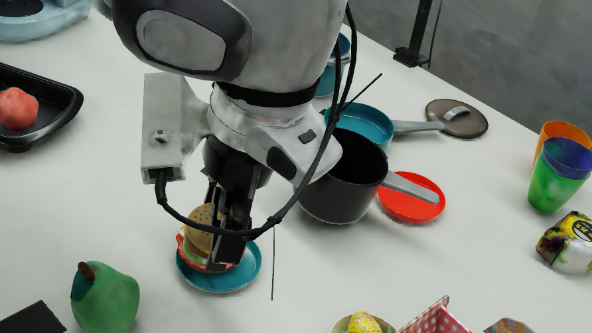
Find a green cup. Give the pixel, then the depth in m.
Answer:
(551, 195), 0.861 m

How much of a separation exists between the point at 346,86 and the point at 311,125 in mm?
51

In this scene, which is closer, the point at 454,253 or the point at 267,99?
the point at 267,99

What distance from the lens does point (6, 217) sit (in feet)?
2.437

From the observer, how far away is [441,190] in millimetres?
880

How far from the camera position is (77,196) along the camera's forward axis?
0.787 meters

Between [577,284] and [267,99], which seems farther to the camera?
[577,284]

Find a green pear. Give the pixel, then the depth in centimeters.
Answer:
[101,302], 59.8 centimeters

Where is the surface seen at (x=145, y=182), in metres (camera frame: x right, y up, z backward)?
(-0.126, -0.014, -0.529)

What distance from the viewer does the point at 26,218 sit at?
74.6 centimetres

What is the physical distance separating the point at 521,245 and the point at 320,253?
289 millimetres

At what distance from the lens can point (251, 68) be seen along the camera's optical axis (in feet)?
1.662

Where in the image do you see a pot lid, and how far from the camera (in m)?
(472, 121), 1.044 m

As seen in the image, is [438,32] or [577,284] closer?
[577,284]

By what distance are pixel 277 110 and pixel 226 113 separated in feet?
0.154

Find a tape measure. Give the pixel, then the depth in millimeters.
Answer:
(559,246), 791 millimeters

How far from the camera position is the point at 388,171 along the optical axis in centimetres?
79.7

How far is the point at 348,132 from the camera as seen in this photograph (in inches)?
32.76

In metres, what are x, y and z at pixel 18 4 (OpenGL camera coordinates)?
(-0.450, 0.262, -1.049)

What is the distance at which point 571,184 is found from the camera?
83.9 cm

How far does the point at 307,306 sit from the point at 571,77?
88.6 centimetres
